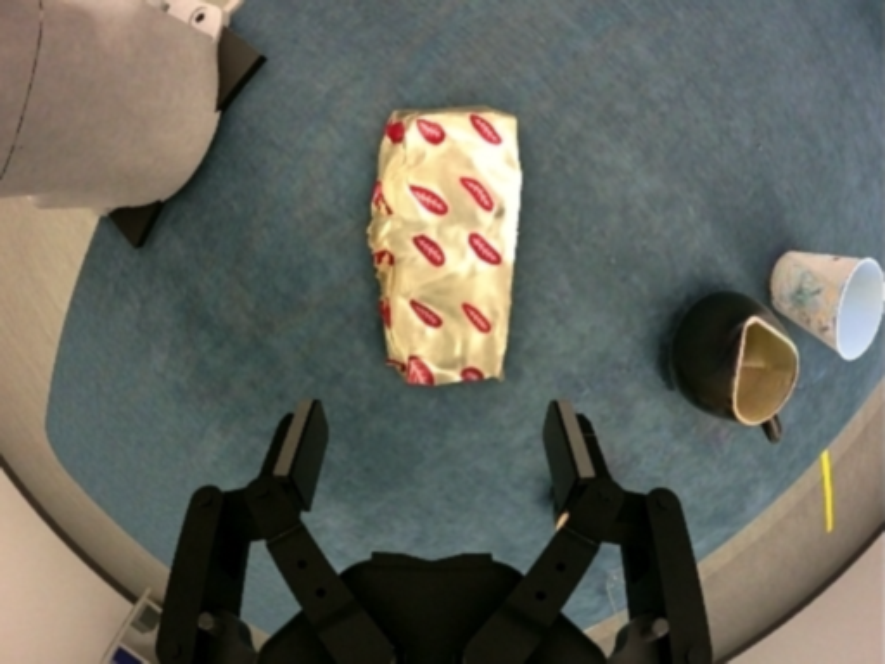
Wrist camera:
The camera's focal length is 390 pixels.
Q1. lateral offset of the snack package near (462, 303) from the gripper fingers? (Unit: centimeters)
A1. From here, 1.4 cm right.

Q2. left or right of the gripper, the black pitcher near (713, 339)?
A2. From what I can see, right.

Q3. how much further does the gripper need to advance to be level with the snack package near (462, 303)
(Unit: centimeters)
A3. Looks like 8.2 cm.

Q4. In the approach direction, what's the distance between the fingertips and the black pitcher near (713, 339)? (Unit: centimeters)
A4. Roughly 5.4 cm.

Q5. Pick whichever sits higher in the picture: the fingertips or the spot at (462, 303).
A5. In the picture, the spot at (462, 303) appears higher than the fingertips.

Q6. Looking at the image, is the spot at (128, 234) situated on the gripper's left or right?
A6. Left, that's it.

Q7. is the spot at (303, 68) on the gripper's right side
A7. no

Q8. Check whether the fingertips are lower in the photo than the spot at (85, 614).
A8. No.

